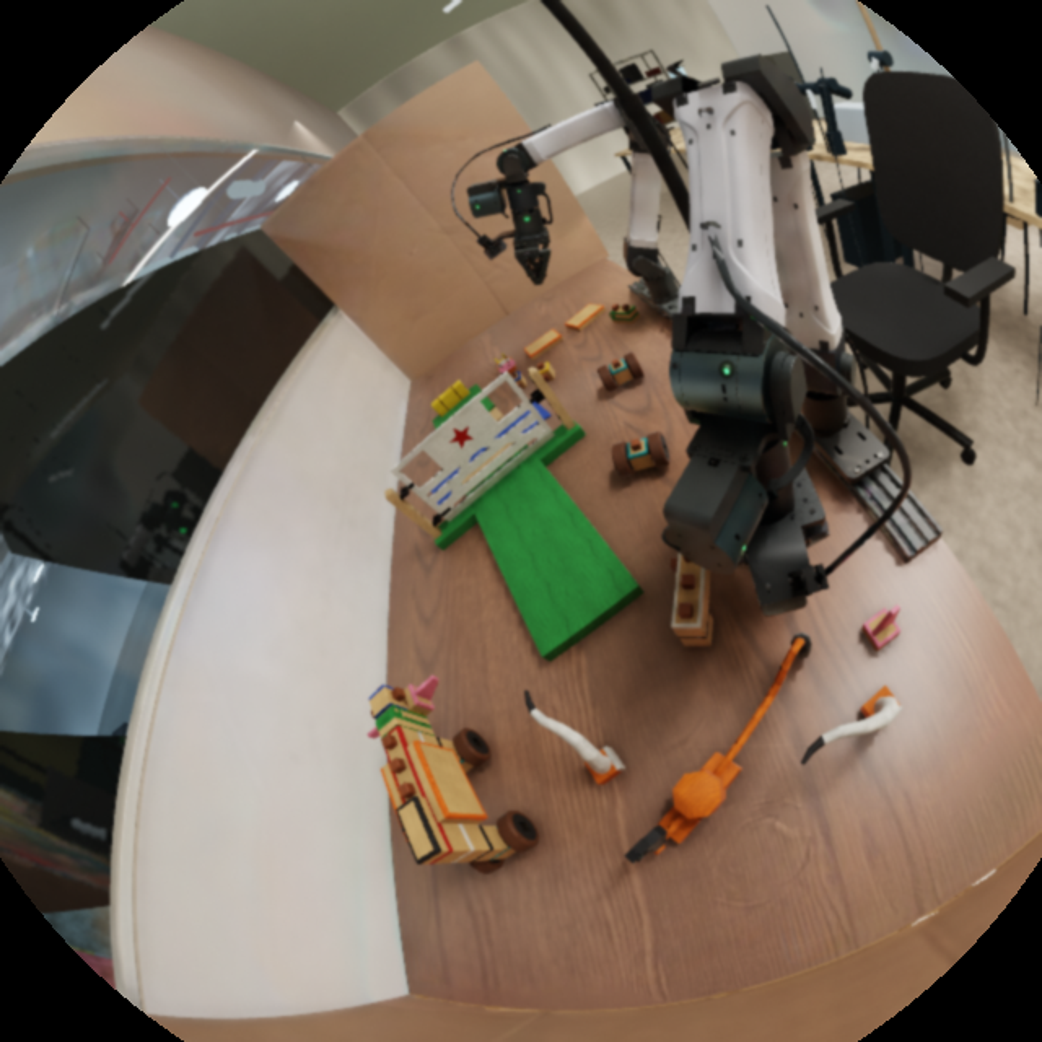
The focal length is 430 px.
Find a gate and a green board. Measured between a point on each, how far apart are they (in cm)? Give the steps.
Gate: pixel (471, 430), depth ≈ 68.3 cm
Green board: pixel (547, 572), depth ≈ 58.8 cm
Difference across the image ≈ 24.8 cm
Depth difference = 68.3 − 58.8 = 9.5 cm
Distance = √(difference across the image² + depth difference²) = √(24.8² + 9.5²) = 26.6 cm
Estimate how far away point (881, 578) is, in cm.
34.2
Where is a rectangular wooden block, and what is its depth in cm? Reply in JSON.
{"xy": [692, 591], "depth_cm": 40.9}
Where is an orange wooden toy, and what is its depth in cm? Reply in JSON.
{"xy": [682, 818], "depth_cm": 31.3}
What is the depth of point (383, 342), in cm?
131.1
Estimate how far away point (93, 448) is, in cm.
37.1
